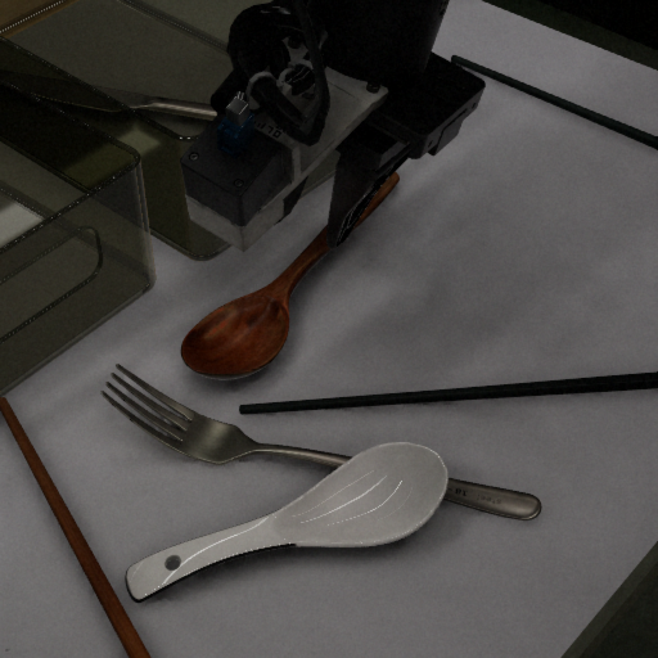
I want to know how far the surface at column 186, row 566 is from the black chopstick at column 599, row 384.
Approx. 8.0 in

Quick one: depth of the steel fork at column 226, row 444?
Approx. 22.7 in

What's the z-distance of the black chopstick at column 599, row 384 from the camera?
Approx. 23.4 in

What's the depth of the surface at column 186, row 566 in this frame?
Approx. 20.4 in

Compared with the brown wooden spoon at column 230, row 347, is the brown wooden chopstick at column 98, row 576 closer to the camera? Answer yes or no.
Yes

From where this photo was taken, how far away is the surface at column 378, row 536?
Approx. 20.9 in

